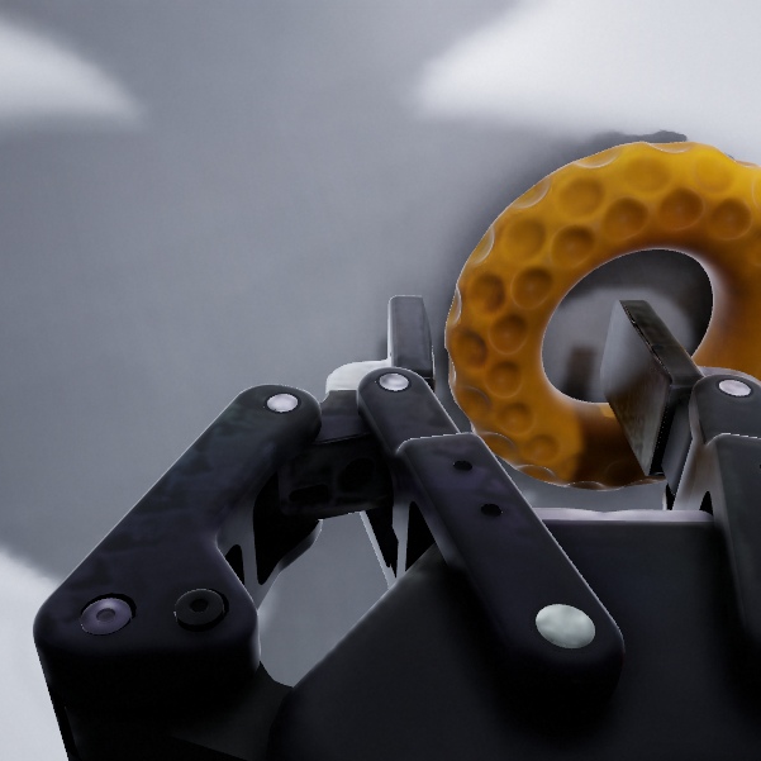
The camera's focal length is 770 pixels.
Robot, how far up or down in your own frame do you need to shift to line up with the surface at (46,236), in cm? 1.7 up
Robot, how far up or down in your own frame do you need to shift to line up with the surface at (337,598), in cm? 9.9 down
The gripper needs to line up with the surface at (46,236); what side-to-side move does that take, in cm? 10.5 left
Left or right: where is the surface at (731,328) relative to the jaws? right
